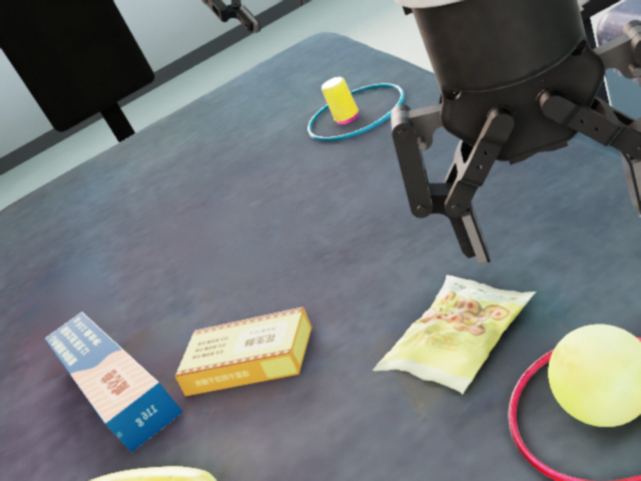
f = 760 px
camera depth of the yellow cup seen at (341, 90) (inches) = 41
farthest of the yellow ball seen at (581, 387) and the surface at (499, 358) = surface at (499, 358)
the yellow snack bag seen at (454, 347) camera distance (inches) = 24
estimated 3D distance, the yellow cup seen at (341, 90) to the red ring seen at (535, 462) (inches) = 26
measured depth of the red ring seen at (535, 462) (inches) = 20
